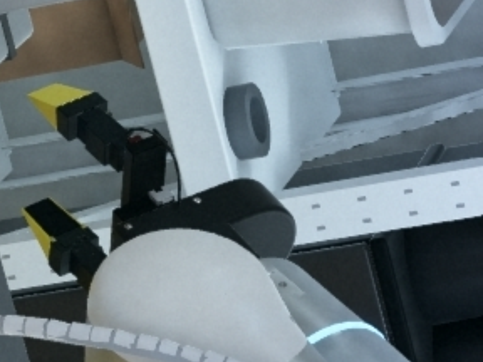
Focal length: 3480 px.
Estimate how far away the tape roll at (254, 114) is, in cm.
366.3
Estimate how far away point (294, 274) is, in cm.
197.1
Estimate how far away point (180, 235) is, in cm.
182.4
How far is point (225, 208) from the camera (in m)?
2.043
